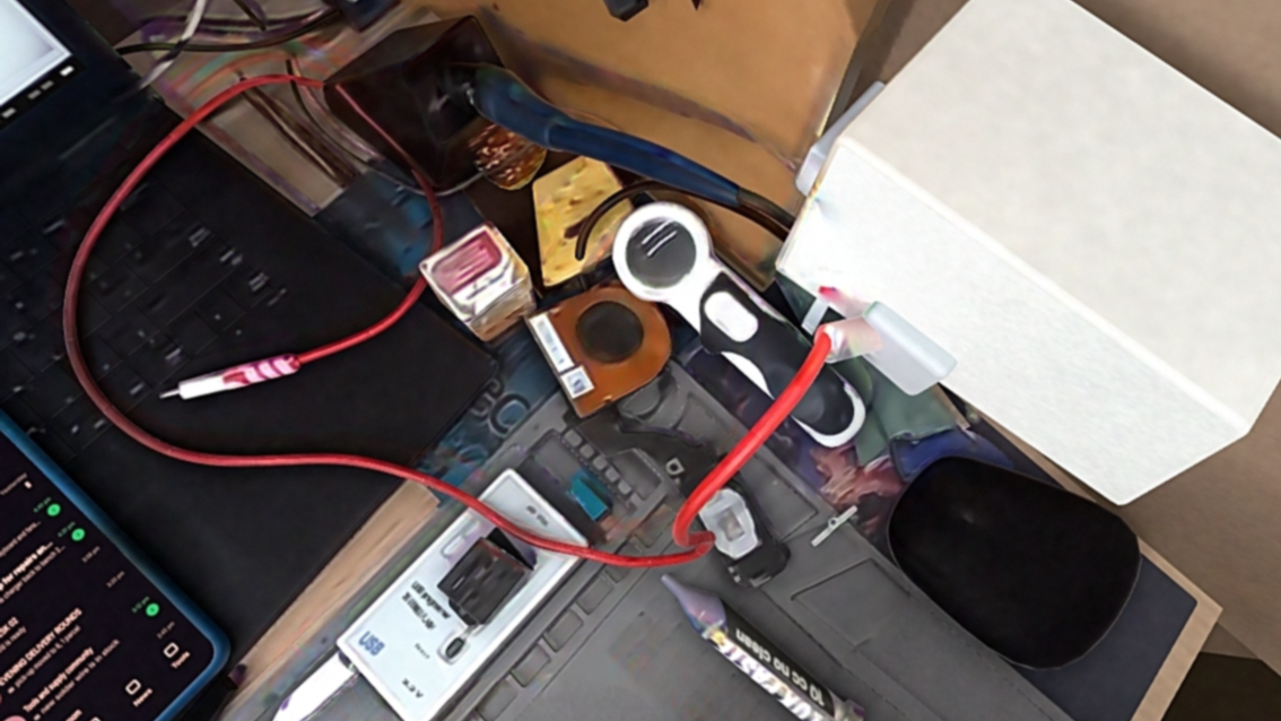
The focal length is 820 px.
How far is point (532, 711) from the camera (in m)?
0.35
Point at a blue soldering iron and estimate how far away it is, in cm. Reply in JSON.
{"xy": [500, 94], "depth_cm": 34.1}
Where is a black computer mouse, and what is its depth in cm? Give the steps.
Location: (1057, 570)
Opposite edges: (903, 491), (1115, 619)
Apparent span = √((1115 − 903)² + (619 − 491)²) = 248 px
True span ≈ 11.0 cm
Distance from the camera = focal length × true span / apparent span = 820 × 11.0 / 248 = 36.4 cm
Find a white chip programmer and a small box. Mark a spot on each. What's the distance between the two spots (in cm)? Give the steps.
White chip programmer: pixel (411, 639), depth ≈ 33.2 cm
Small box: pixel (497, 294), depth ≈ 34.9 cm
Gap across the image ≈ 14.3 cm
Depth gap = 34.9 − 33.2 = 1.7 cm
Total distance = √(gap across the image² + depth gap²) = √(14.3² + 1.7²) = 14.4 cm
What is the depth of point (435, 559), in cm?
34.3
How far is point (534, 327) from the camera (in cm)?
38.5
